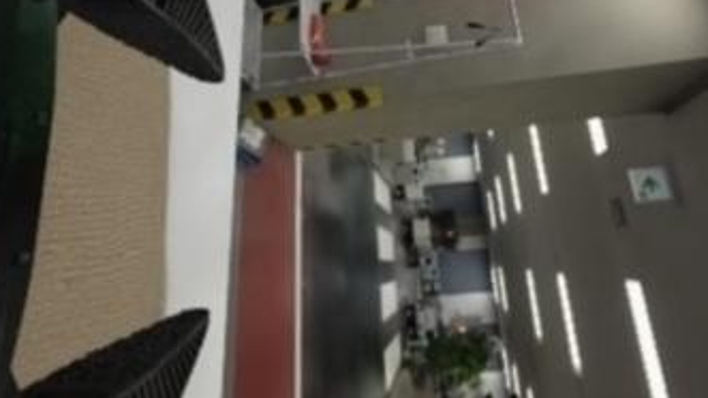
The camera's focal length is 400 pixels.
From the viewpoint of this photo, the spot at (93, 159) is 34.0 cm away.
From the viewpoint of this photo, the spot at (148, 127) is 39.9 cm away.
From the viewpoint of this photo, the spot at (69, 152) is 32.1 cm away.
From the viewpoint of this photo, the spot at (182, 88) is 47.2 cm away.
From the viewpoint of this photo, the spot at (159, 317) is 42.2 cm away.
From the viewpoint of this photo, the spot at (140, 249) is 39.5 cm away.
From where the picture was taken, the spot at (80, 337) is about 34.0 cm away.
